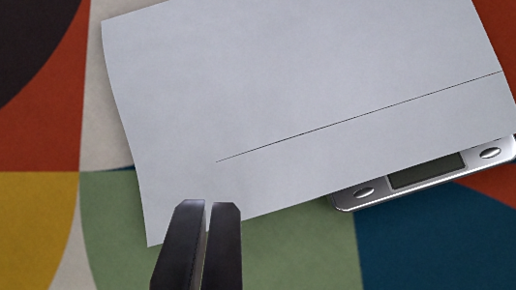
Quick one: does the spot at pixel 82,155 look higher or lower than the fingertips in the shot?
higher

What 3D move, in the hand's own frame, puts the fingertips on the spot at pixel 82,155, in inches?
3.4 inches left, then 0.5 inches down, then 3.9 inches forward

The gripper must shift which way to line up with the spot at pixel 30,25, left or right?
left

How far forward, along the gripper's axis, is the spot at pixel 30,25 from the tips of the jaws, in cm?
14.0 centimetres

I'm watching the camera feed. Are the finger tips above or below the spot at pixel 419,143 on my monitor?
below

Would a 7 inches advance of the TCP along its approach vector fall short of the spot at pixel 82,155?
no

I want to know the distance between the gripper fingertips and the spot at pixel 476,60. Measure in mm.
169 millimetres

